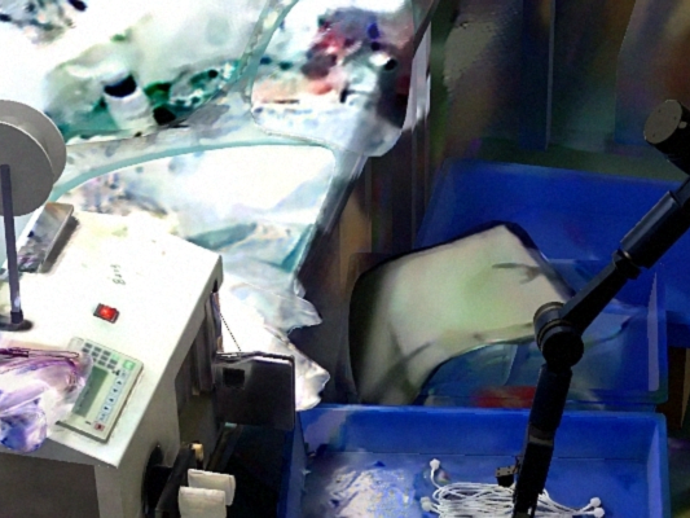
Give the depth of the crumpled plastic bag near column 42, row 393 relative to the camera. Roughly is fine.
4.0 m
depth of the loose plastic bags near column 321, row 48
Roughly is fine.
5.5 m
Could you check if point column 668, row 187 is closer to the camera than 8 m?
yes
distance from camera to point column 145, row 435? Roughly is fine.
4.1 m
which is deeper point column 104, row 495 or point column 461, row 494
point column 461, row 494
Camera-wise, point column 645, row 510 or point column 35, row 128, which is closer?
point column 35, row 128
